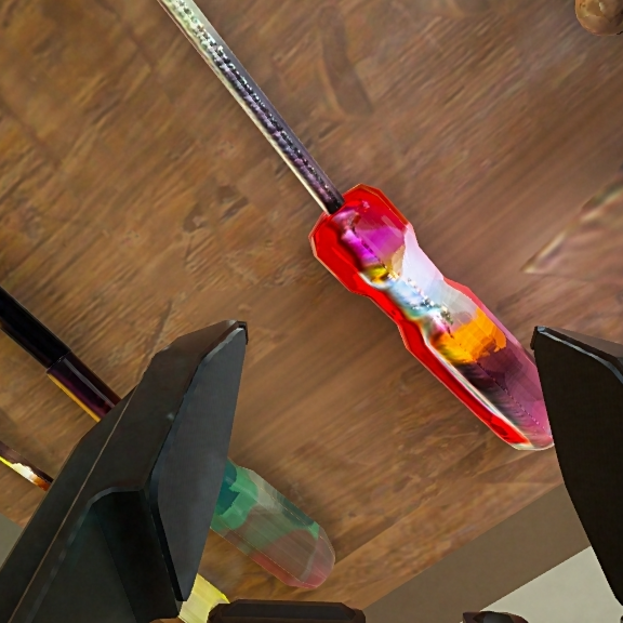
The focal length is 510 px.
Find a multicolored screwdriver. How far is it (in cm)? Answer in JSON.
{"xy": [486, 365], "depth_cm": 14.4}
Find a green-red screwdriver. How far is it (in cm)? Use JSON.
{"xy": [275, 542], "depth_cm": 17.4}
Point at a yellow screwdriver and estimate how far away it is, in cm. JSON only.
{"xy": [23, 463], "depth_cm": 17.6}
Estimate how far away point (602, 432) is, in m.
0.080
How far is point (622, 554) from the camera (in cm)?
7.3
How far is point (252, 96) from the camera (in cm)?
11.7
